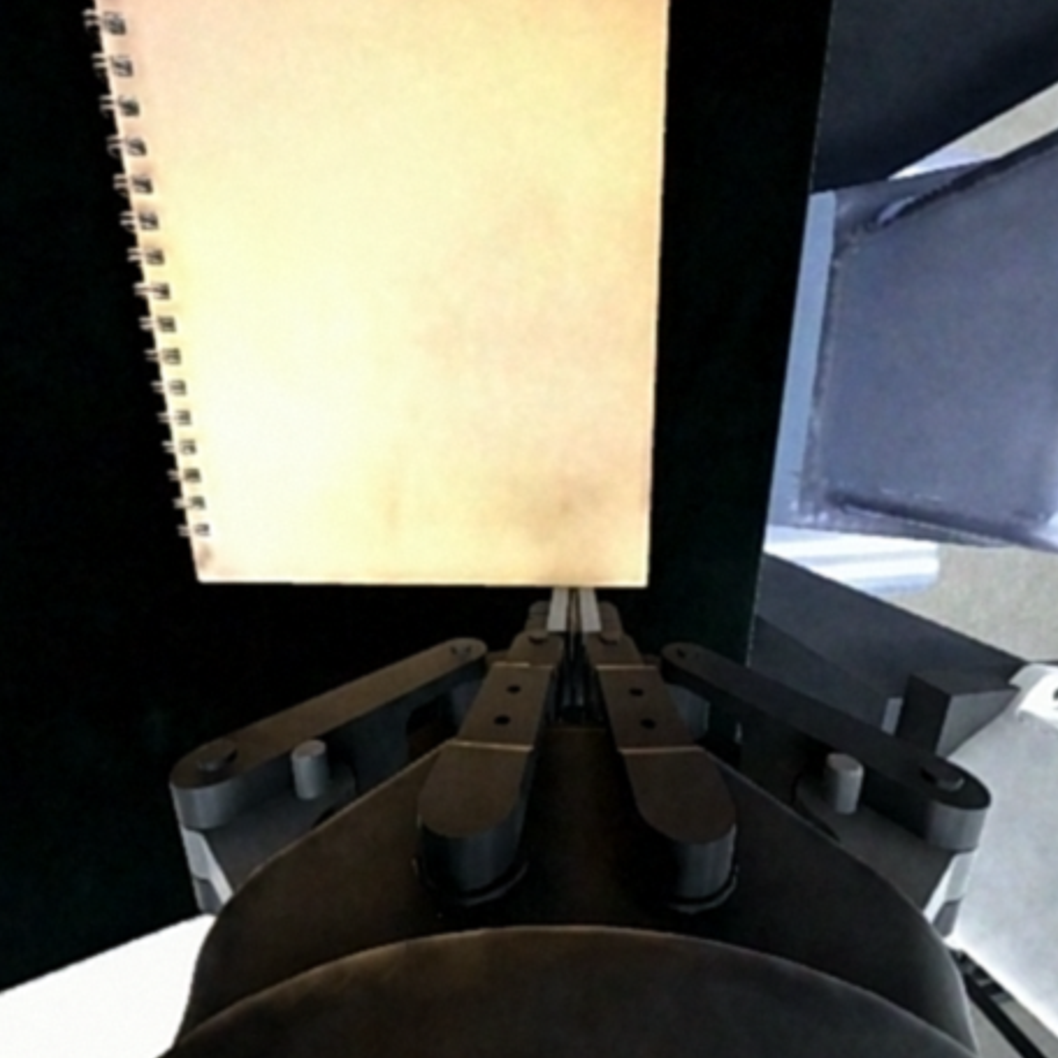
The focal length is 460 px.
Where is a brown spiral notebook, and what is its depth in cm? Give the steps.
Location: (490, 233)
Endpoints: (132, 285), (658, 285)
Size in pixels = 658 − 132 = 526 px
Actual size ≈ 14.6 cm
Distance from the camera = focal length × actual size / size in pixels = 460 × 14.6 / 526 = 12.8 cm
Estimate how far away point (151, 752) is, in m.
0.167
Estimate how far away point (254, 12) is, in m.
0.113
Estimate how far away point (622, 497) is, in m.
0.147
